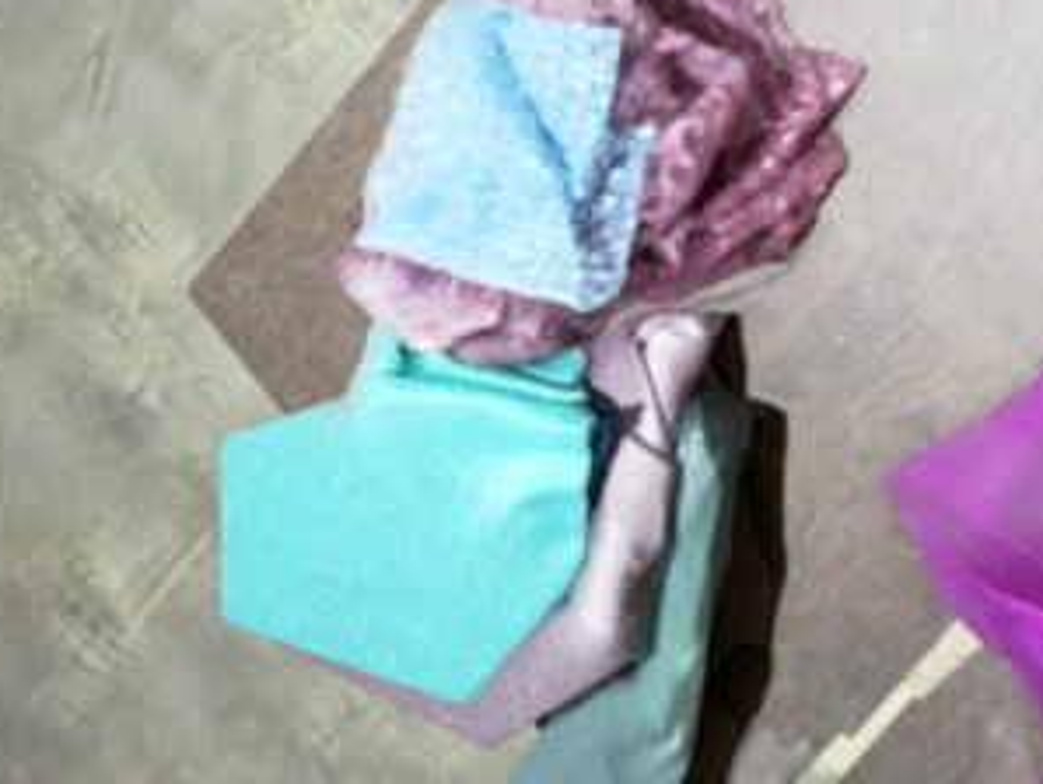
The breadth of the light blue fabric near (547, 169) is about 0.2 m.
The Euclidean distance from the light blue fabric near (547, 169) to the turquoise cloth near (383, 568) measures 0.3 m.
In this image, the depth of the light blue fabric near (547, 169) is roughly 3.3 m.
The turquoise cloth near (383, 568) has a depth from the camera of 3.4 m.
